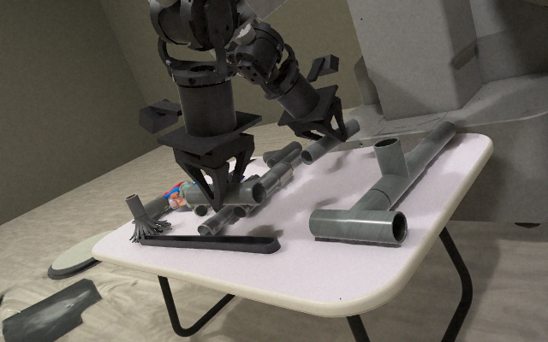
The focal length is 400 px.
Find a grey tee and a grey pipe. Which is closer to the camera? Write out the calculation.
Grey tee: pixel (344, 226), depth ≈ 41.7 cm
Grey pipe: pixel (324, 148), depth ≈ 66.8 cm
Comparison: 41.7 < 66.8
Closer to the camera: grey tee
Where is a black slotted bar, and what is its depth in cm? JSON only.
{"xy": [220, 240], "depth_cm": 54.3}
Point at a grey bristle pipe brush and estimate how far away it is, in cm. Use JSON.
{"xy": [141, 227], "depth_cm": 65.5}
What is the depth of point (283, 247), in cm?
47.3
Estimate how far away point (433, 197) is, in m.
0.457
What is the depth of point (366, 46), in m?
0.849
